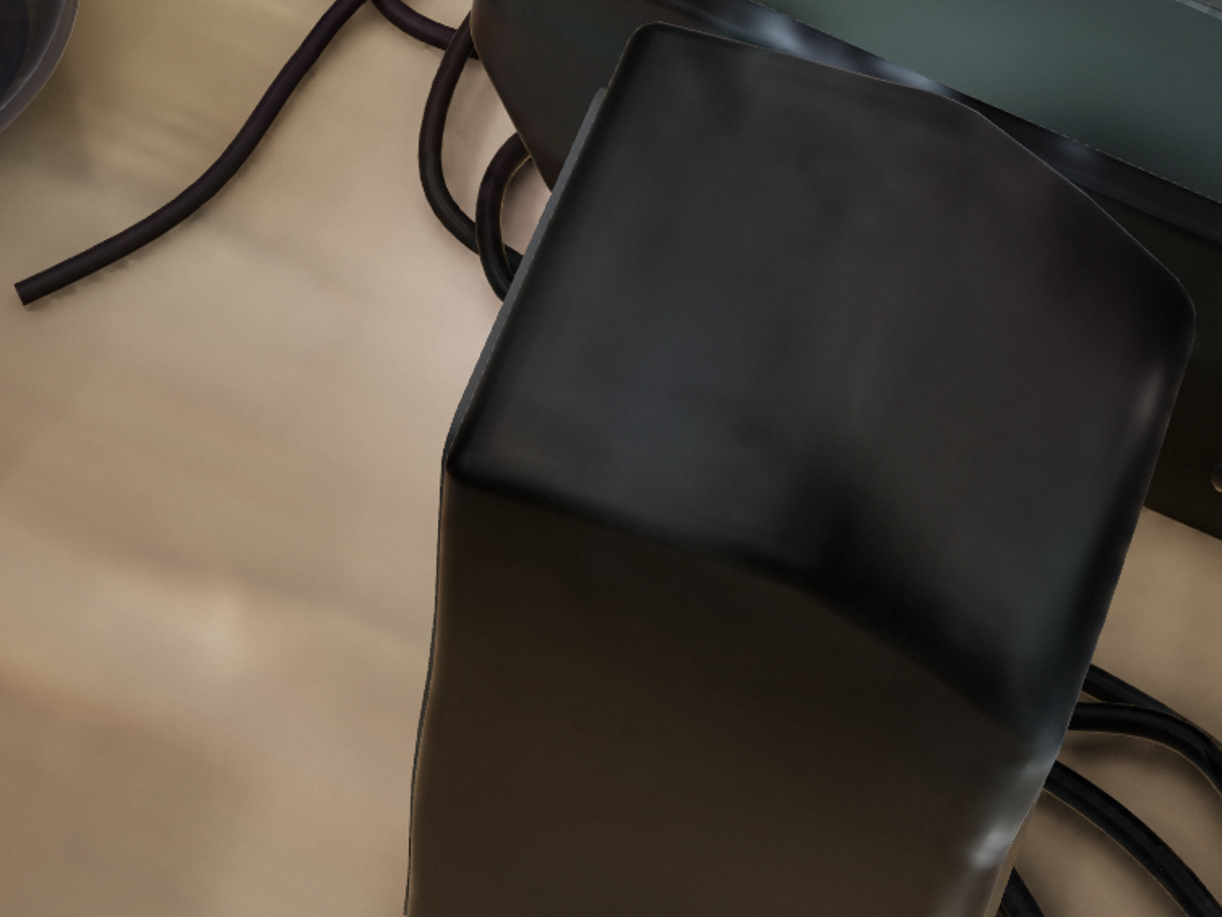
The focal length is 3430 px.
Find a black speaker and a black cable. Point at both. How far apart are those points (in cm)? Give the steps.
Black speaker: pixel (654, 779), depth: about 35.6 cm
Black cable: pixel (489, 249), depth: about 49.7 cm
Gap across the image: about 7.1 cm
Depth gap = 49.7 - 35.6 = 14.1 cm
Straight-line distance = sqrt(gap across the image^2 + depth gap^2) = sqrt(7.1^2 + 14.1^2) = 15.8 cm
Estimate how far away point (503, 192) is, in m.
0.505
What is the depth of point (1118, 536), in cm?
32.8
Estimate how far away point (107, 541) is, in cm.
48.6
